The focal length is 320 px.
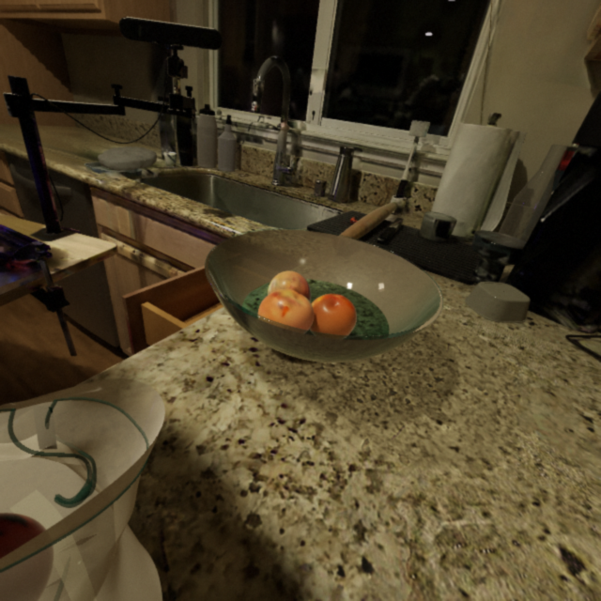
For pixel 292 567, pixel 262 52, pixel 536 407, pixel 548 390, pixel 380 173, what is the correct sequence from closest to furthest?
1. pixel 292 567
2. pixel 536 407
3. pixel 548 390
4. pixel 380 173
5. pixel 262 52

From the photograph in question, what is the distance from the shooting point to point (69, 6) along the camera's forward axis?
125.9 cm

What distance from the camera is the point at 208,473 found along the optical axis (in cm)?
26.3

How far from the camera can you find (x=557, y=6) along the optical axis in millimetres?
798

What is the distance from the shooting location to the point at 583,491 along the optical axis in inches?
11.58

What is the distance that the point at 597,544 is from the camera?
256 mm

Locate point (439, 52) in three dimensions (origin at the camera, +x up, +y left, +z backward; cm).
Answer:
(78.9, -44.0, -101.4)

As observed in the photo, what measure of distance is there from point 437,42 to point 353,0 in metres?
0.332

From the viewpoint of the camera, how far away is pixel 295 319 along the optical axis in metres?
0.363

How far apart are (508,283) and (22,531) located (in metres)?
0.731

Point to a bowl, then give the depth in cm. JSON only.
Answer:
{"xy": [240, 285], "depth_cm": 44.3}

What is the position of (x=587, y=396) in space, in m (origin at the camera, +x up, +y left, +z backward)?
(-0.124, -0.369, -0.410)

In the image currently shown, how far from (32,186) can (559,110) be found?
176.0cm

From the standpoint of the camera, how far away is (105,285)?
134.7cm

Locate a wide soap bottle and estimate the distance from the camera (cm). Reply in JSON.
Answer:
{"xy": [203, 145], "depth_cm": 135.8}

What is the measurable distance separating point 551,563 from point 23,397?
1.761m

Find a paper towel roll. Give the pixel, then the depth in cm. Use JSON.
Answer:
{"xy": [478, 185], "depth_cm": 87.0}

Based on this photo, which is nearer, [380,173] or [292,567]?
[292,567]

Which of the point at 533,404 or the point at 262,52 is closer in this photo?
the point at 533,404

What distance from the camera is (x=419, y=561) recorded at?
0.230 m
